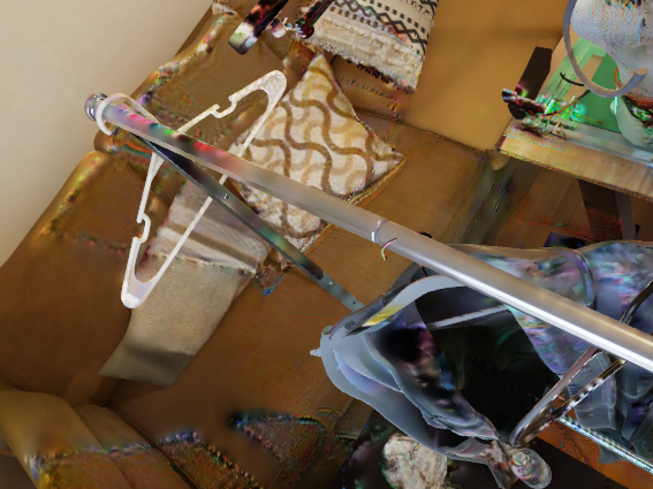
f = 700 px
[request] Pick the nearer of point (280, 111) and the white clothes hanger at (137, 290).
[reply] white clothes hanger at (137, 290)
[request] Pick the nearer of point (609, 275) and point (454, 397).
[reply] point (609, 275)
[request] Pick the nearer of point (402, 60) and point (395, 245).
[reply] point (395, 245)
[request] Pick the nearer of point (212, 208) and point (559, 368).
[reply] point (559, 368)
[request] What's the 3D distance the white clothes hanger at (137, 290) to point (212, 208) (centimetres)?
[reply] 105.5
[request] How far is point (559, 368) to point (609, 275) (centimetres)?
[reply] 17.6
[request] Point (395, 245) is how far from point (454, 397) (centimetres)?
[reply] 27.5
